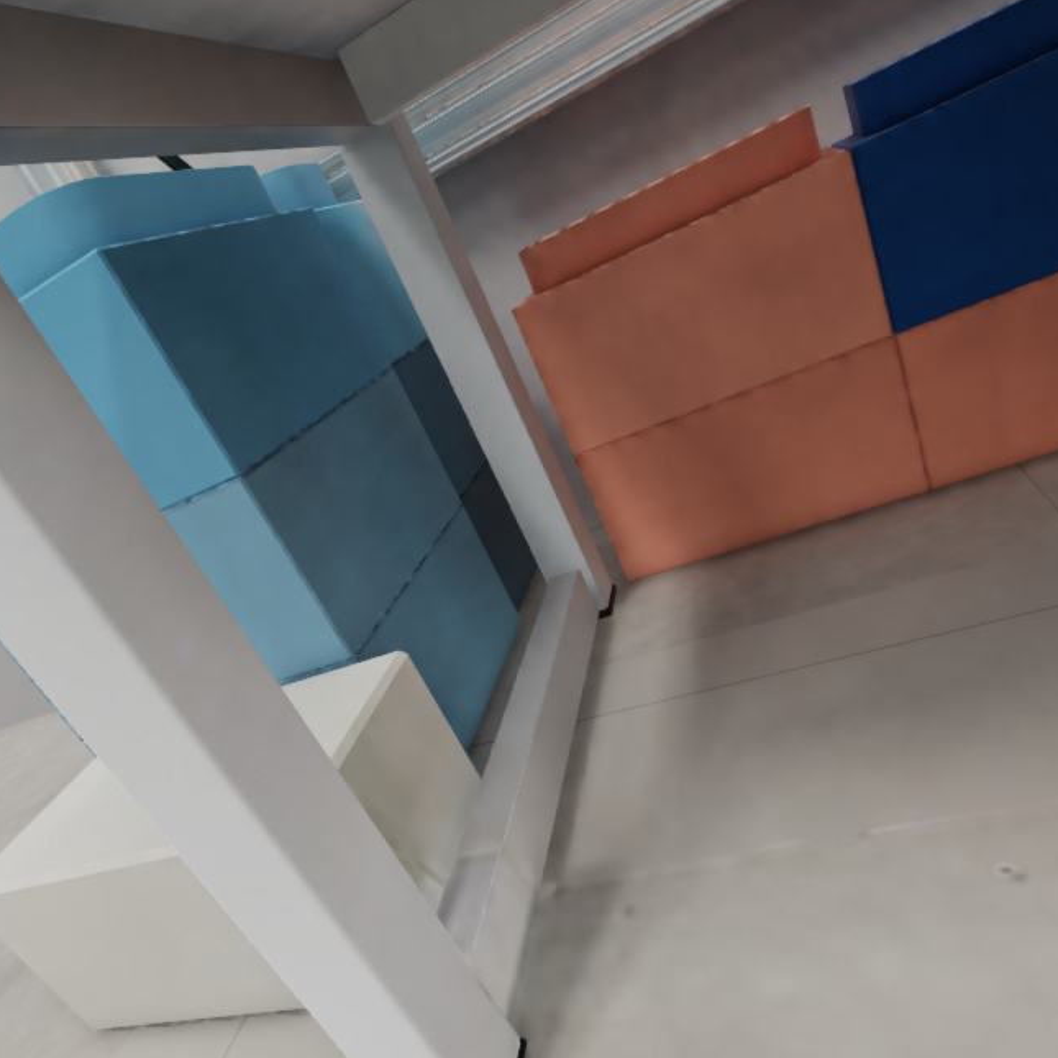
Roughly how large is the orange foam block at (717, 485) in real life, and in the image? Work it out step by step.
Physical size ≈ 29.8 cm
Edge pixels: (605, 529), (911, 412)
Size in pixels = √((911 - 605)² + (529 - 412)²) = 328 px
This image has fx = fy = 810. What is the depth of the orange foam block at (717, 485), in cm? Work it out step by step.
Depth = focal length · physical size / size in pixels = 810 · 29.8 / 328 = 73.6 cm
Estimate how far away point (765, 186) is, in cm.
66.4
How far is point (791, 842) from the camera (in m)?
0.470
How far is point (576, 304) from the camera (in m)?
0.729
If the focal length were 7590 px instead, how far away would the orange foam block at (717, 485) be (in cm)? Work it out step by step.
Depth = focal length · physical size / size in pixels = 7590 · 29.8 / 328 = 689.6 cm
